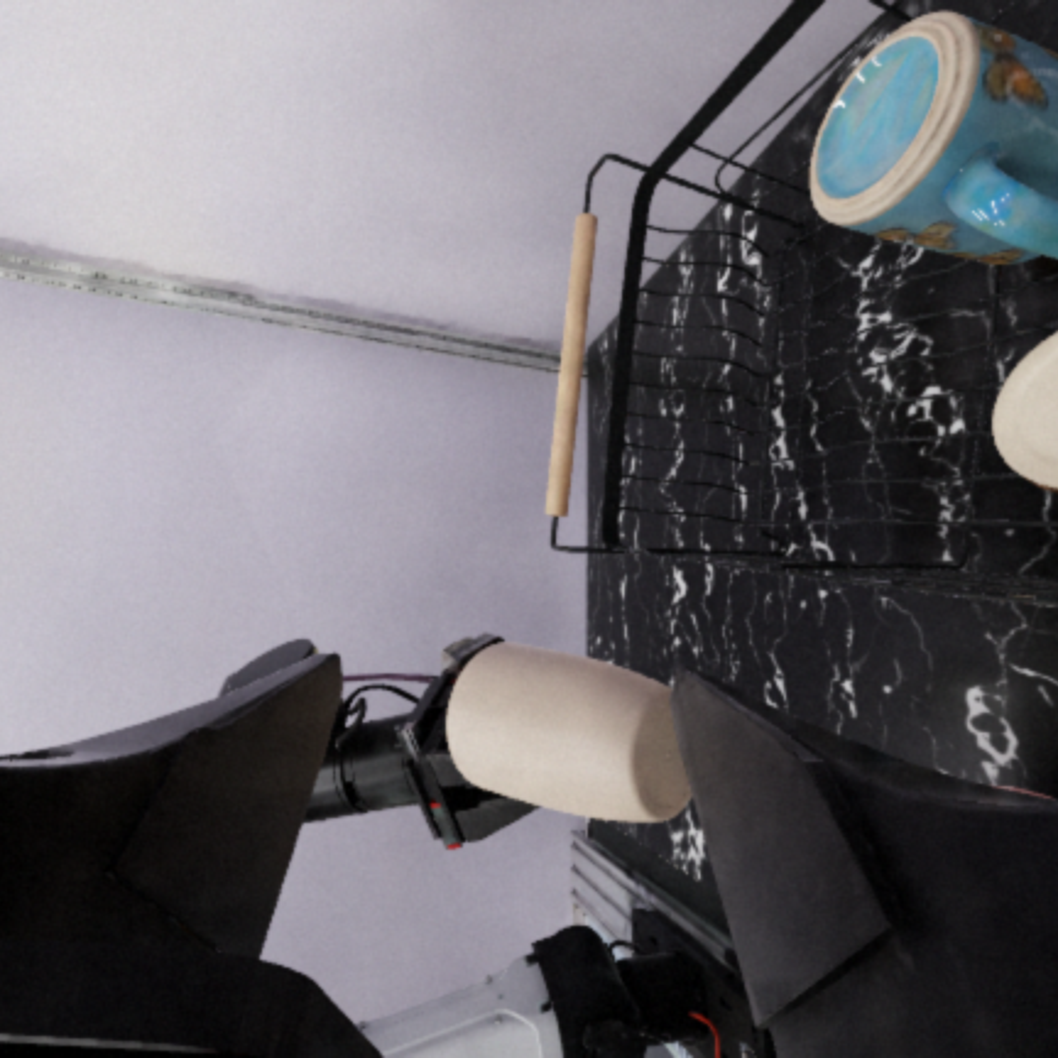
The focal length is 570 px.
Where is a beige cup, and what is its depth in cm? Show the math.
Position in the image: (579, 748)
Edges: (554, 810), (592, 659)
Span in pixels = sqrt((592 - 554)^2 + (810 - 659)^2) = 156 px
True span ≈ 6.9 cm
Distance = focal length * true span / span in pixels = 570 * 6.9 / 156 = 25.2 cm
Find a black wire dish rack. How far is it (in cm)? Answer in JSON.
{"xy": [576, 324], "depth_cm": 46.6}
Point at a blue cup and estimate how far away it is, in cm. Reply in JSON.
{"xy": [944, 150], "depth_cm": 24.7}
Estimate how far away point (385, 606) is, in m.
0.823
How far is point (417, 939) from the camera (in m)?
0.757
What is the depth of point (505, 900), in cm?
79.7
